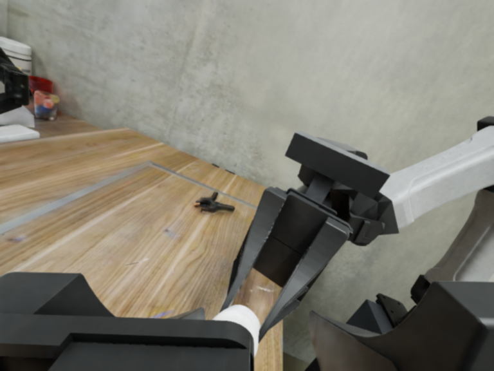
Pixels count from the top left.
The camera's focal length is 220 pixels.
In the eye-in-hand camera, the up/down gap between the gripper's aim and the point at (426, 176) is 46 millimeters up.
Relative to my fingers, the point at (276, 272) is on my right.
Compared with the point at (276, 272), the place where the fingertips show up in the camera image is lower.
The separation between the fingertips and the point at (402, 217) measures 241 millimeters.
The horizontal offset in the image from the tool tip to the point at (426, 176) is 215 millimeters to the right.
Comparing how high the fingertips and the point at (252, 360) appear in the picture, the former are higher.
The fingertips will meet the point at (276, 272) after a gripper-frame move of 22 millimeters to the right, 35 millimeters down and 81 millimeters forward.
